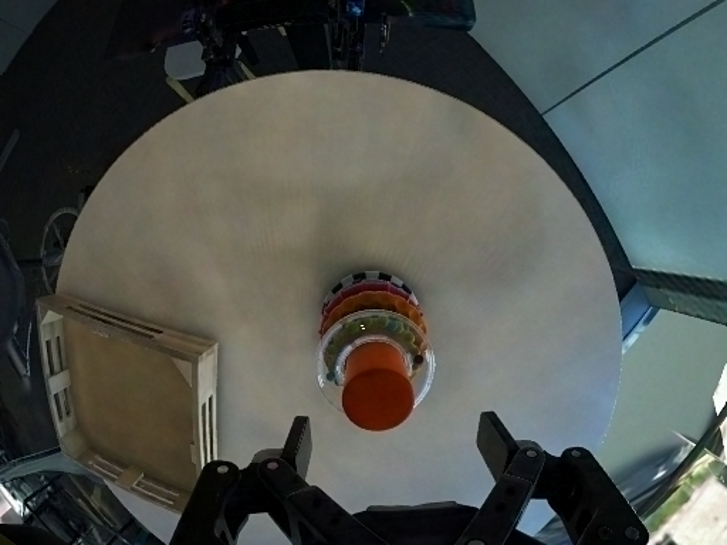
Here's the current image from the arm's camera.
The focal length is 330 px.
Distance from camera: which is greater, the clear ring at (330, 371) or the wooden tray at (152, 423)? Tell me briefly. Probably the wooden tray.
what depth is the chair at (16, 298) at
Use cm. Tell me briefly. Estimated at 68.3 cm.
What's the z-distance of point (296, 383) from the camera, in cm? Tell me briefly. About 36.7 cm.
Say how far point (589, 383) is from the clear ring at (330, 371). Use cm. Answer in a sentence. I'd say 39.0 cm.
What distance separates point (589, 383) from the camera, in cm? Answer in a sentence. Its depth is about 37.0 cm.
